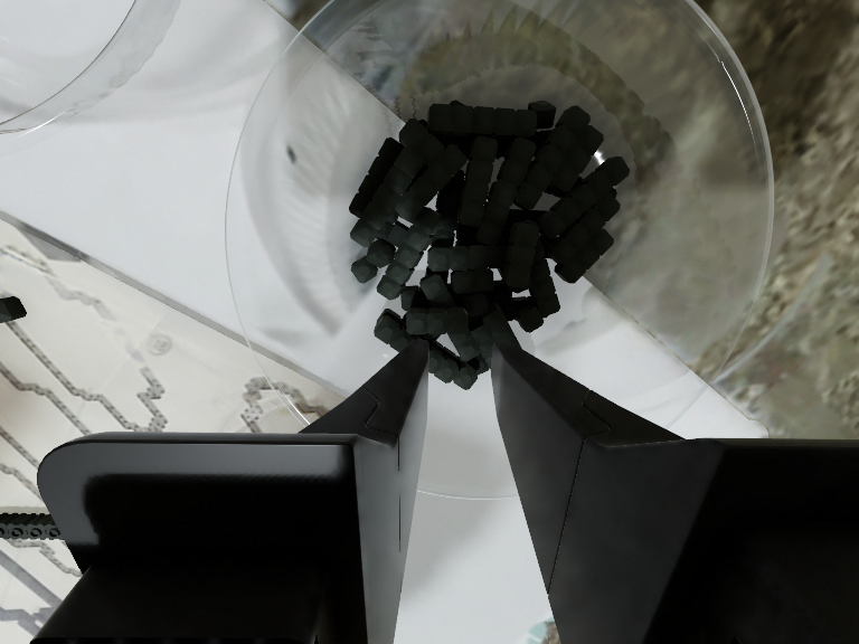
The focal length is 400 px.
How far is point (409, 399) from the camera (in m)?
0.070
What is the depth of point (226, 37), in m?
0.137
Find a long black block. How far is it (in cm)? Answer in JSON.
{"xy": [478, 185], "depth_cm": 14.1}
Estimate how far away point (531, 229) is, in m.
0.140
